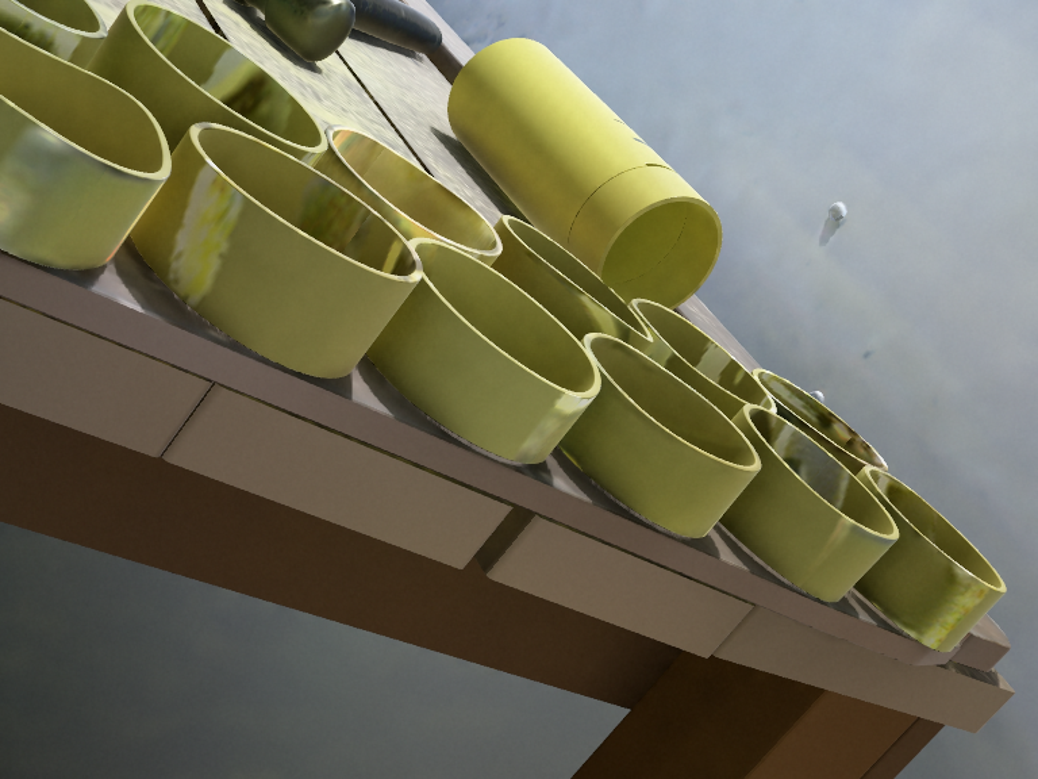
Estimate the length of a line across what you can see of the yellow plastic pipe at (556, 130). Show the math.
Real span ≈ 5.0 cm
Edge pixels: (500, 187), (594, 94)
Apparent span = √((594 − 500)² + (187 − 94)²) = 132 px
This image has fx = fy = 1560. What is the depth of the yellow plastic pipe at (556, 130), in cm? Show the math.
Distance from the camera = focal length × real span / apparent span = 1560 × 5.0 / 132 = 59.1 cm
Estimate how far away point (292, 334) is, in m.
0.280
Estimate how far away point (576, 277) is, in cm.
43.2
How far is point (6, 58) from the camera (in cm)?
28.1
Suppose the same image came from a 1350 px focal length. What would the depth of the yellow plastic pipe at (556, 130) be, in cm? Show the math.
Distance from the camera = focal length × real span / apparent span = 1350 × 5.0 / 132 = 51.1 cm
